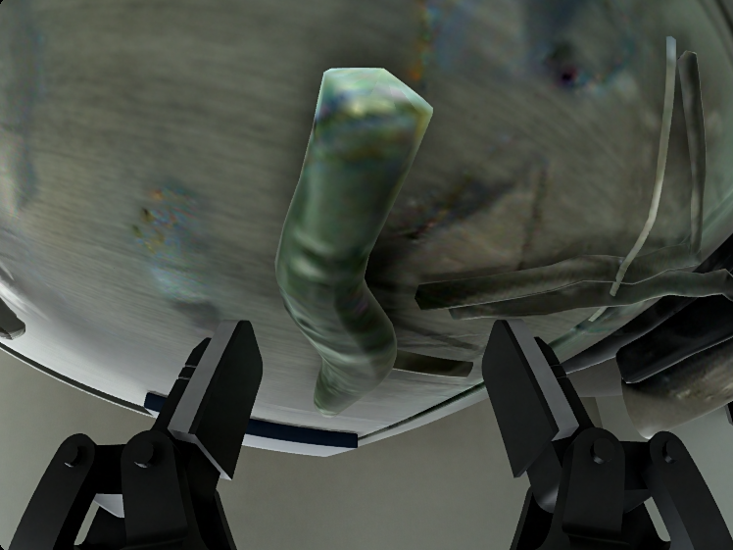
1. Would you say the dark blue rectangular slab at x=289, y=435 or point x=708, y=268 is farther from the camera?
That would be the dark blue rectangular slab at x=289, y=435.
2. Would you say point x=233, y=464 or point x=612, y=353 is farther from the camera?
That would be point x=612, y=353.
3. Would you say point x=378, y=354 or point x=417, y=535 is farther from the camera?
That would be point x=417, y=535.
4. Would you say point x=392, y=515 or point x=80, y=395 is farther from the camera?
That would be point x=392, y=515.
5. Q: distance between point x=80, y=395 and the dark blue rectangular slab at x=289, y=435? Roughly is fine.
Straight line: 112 centimeters.
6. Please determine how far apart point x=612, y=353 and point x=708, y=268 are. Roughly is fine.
About 11 centimeters apart.
